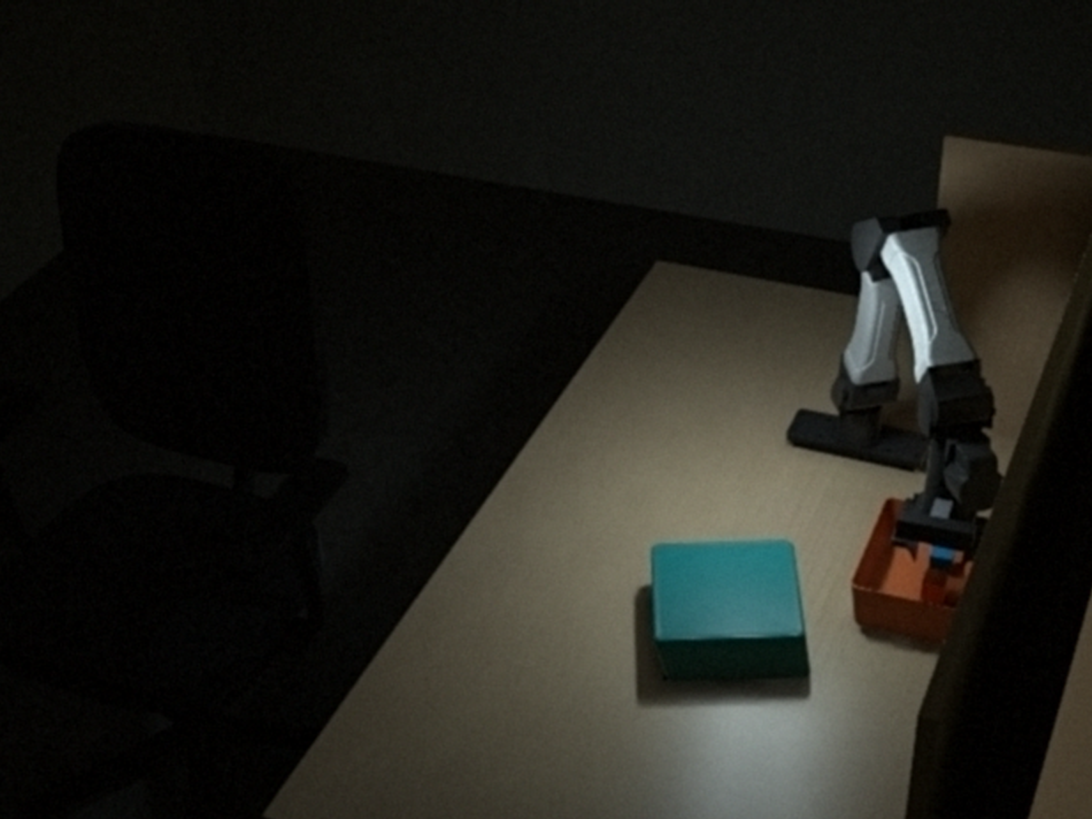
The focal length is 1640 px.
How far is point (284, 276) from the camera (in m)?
2.466
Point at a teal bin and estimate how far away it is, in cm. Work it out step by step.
Pixel: (749, 611)
Edge pixels: (653, 612), (801, 608)
Span in pixels = √((801 - 653)² + (612 - 608)²) = 148 px
Physical span ≈ 18.3 cm
Depth = focal length × physical span / span in pixels = 1640 × 18.3 / 148 = 202.8 cm
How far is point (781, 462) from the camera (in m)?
2.356
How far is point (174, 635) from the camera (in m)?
2.529
